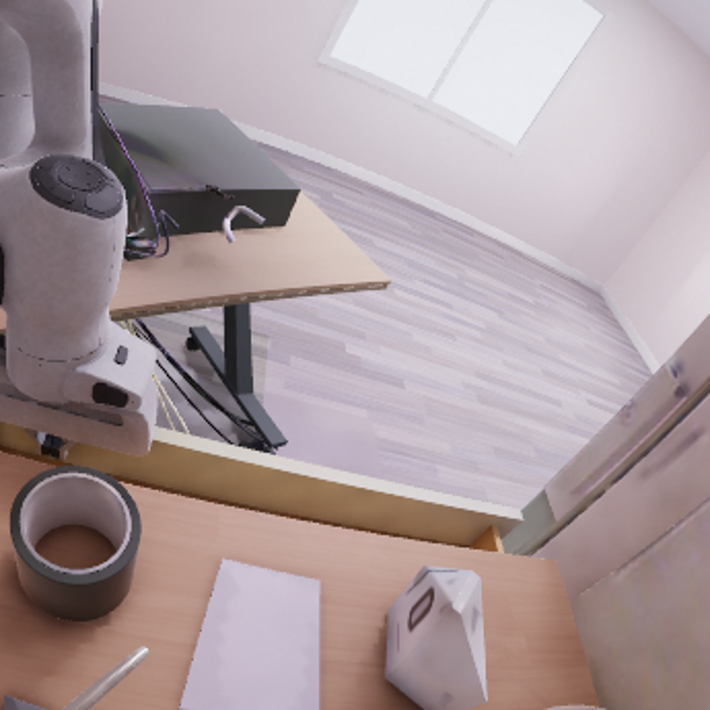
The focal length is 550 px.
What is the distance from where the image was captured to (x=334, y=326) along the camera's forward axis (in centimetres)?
244.4

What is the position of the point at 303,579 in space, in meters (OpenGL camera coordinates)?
(-0.045, -0.186, -0.430)

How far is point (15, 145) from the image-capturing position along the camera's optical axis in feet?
2.033

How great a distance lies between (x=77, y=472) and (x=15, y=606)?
110 millimetres

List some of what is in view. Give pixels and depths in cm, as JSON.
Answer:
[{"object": "black tape roll", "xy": [64, 505], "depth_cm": 35.9}, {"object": "white paper", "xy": [276, 622], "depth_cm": 38.9}]

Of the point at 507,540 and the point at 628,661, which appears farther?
the point at 507,540

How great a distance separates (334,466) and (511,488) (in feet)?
2.593

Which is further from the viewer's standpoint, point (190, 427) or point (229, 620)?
point (190, 427)

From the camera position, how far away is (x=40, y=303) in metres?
0.335

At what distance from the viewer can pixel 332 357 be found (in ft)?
7.427

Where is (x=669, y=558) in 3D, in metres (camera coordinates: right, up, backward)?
(0.302, -0.189, -0.436)

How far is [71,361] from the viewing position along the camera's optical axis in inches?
14.91

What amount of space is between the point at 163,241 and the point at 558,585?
854 mm

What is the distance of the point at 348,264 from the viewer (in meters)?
1.179

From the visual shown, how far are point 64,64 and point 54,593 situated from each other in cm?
38.7

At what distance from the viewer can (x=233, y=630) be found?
0.369 meters

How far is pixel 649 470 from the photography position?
0.531 m

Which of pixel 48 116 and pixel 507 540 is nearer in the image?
pixel 48 116
